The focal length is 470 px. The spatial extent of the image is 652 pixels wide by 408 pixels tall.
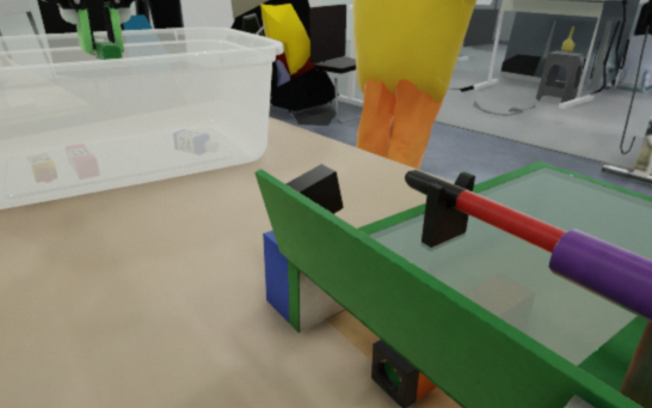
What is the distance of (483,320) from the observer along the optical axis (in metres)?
0.131

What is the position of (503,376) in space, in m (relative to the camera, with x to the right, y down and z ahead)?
(0.051, 0.049, 0.136)

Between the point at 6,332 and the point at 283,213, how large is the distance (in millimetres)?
185

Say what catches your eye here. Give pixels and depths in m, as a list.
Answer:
- crowbar (500,219): 0.233 m

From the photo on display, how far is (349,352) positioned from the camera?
10.18 inches

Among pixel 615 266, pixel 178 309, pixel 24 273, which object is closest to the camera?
pixel 615 266

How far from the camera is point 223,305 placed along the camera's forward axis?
0.958ft

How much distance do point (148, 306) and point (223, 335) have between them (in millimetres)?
57

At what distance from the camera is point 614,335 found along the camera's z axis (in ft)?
0.664

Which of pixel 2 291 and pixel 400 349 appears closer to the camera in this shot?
pixel 400 349

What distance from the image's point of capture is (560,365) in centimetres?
11.6

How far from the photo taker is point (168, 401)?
0.226 m

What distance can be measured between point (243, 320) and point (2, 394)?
4.88 inches

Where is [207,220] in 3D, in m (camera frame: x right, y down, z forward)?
(-0.099, 0.014, 0.390)

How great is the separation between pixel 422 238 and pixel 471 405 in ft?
0.388

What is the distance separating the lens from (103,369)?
0.244 metres

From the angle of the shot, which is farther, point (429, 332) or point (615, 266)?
point (429, 332)

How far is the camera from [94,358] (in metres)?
0.250
